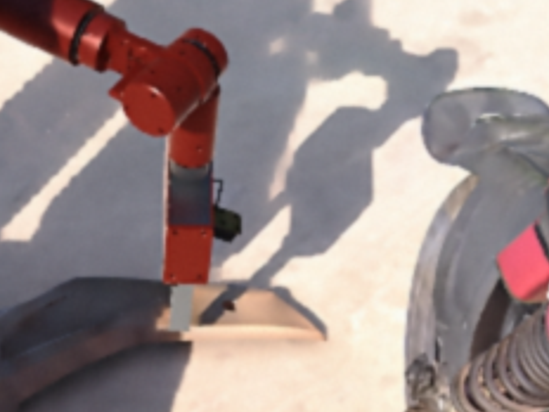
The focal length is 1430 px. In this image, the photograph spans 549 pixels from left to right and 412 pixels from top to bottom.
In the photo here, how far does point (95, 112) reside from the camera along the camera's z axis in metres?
1.840

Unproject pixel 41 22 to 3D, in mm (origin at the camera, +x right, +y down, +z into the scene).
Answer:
(-202, -159, 1225)

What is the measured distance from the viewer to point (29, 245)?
1641 mm

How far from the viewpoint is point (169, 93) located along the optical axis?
1.175 meters

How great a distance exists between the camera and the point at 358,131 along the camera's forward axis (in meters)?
1.774

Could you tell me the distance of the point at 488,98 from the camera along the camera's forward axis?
1.218 metres

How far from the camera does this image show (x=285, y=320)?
1492mm

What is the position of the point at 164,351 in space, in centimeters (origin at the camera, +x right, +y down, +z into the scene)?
(-11.6, 15.2, 149.1)

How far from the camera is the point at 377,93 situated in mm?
1835

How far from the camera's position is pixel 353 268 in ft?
5.178

